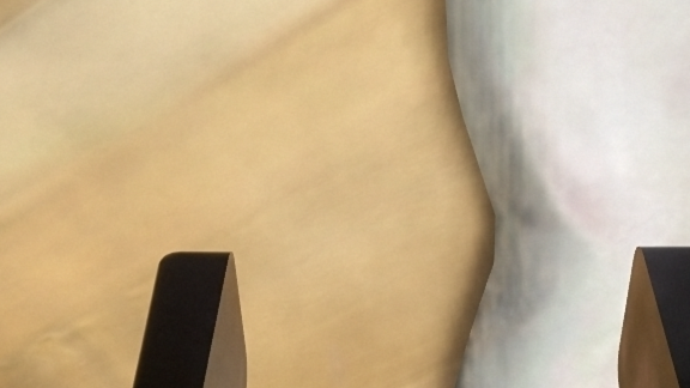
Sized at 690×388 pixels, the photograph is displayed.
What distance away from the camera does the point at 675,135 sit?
19.7 centimetres

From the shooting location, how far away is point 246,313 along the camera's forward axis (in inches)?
9.27

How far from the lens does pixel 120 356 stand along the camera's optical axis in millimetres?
244

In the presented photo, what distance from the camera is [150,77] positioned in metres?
0.202

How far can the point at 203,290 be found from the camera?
13.1cm

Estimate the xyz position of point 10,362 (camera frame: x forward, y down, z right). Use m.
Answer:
(0.245, 0.033, -0.065)

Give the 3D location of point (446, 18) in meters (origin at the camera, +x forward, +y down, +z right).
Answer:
(0.194, -0.027, 0.016)

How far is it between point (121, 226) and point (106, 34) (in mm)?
40

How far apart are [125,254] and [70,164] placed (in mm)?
22

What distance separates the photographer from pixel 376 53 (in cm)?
19.8

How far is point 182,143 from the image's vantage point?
0.210m

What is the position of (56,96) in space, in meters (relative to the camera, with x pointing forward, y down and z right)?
(0.205, -0.016, -0.047)

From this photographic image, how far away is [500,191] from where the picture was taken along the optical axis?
207 millimetres

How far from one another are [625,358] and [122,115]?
0.100m

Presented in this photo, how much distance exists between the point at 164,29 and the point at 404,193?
5.1 centimetres

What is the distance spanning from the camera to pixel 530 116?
196mm

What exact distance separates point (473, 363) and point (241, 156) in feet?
0.200
